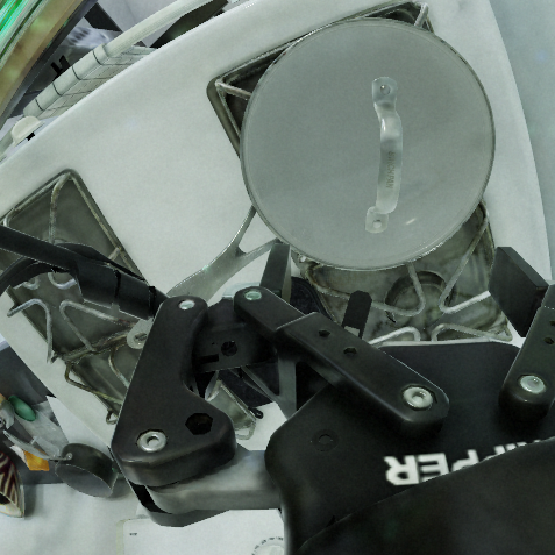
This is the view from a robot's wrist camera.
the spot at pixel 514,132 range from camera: 333 millimetres
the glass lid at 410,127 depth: 253 millimetres
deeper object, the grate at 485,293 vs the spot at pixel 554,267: the spot at pixel 554,267
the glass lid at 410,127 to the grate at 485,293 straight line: 250 millimetres
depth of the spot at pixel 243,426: 582 millimetres
